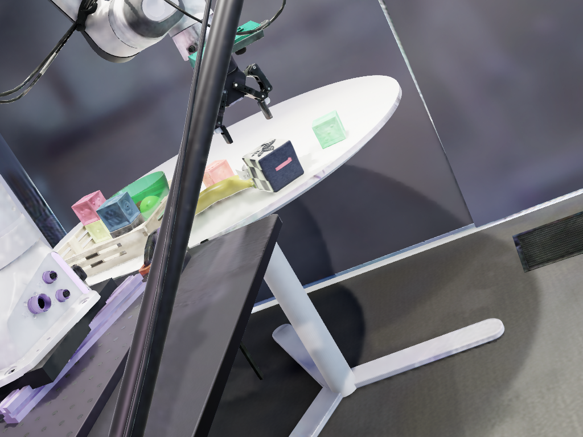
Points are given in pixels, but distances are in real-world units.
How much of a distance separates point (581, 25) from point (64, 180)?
1878mm

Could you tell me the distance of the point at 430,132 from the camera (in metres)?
2.208

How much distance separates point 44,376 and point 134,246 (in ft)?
1.746

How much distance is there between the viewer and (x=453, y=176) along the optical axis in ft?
7.421

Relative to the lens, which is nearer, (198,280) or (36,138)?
(198,280)

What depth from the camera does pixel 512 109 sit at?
6.987ft

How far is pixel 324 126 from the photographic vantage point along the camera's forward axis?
132.9 centimetres

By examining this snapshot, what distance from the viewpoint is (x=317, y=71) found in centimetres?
217.0

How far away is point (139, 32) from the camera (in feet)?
3.422

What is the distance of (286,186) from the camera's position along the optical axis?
1231 millimetres

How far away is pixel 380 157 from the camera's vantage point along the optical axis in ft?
7.446

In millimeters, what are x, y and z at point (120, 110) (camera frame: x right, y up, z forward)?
(-612, 387, 2324)

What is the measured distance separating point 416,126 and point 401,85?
152 mm

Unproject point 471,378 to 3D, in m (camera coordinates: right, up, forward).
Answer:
(0.461, -0.410, 1.659)

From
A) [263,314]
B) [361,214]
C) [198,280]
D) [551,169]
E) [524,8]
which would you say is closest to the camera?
[198,280]

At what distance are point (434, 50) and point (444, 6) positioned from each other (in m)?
0.137

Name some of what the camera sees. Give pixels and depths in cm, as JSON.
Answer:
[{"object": "printed cube", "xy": [275, 165], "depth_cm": 120.8}, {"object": "green block", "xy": [325, 134], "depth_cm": 133.6}, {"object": "pink block", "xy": [87, 207], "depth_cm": 149.5}, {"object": "blue block", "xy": [123, 212], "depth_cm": 129.9}]

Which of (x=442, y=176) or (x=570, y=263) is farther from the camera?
(x=442, y=176)
